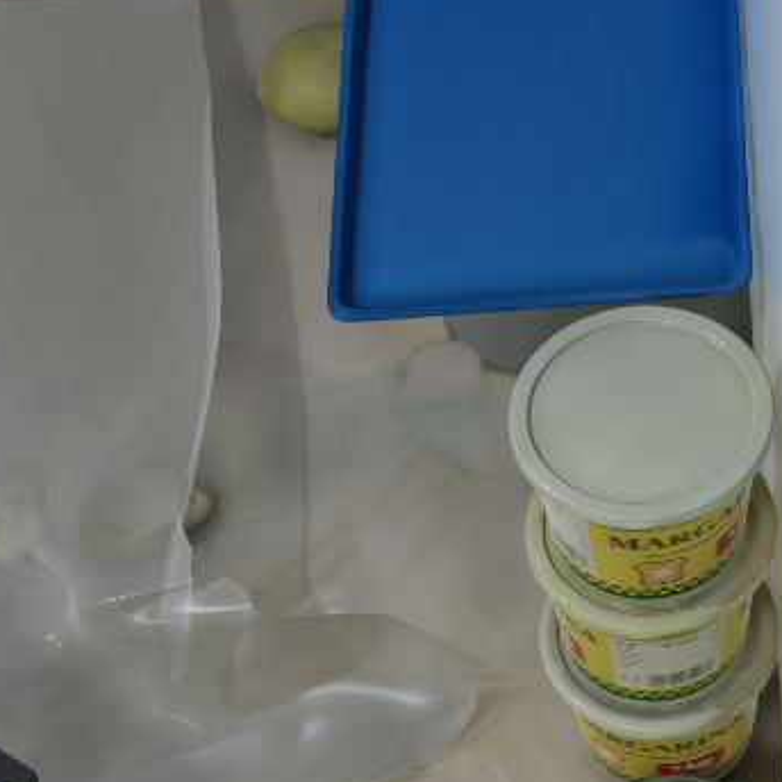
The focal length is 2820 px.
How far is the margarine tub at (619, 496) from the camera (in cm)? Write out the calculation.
True span: about 16.1 cm
Edges: (589, 590), (675, 309)
Span in pixels = sqrt((675 - 589)^2 + (590 - 309)^2) = 294 px
Depth = focal length * true span / span in pixels = 2820 * 16.1 / 294 = 154.4 cm
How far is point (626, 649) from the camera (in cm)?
157.2
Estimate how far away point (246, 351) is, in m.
1.960
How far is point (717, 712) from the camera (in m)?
1.620
